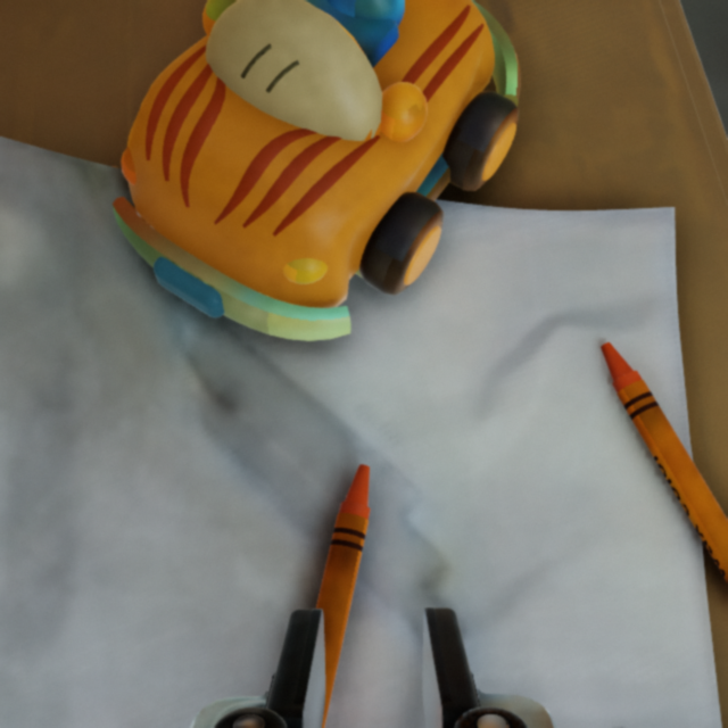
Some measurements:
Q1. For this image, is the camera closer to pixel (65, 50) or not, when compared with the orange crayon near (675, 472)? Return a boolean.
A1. false

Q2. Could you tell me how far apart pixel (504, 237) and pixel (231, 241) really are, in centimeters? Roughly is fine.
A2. Somewhere around 8 cm.

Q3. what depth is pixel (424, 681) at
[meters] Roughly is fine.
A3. The depth is 0.17 m.

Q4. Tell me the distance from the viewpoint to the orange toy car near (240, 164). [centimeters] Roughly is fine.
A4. About 20 cm.

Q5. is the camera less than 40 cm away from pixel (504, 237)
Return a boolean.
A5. true

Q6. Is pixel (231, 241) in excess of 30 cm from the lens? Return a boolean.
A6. false

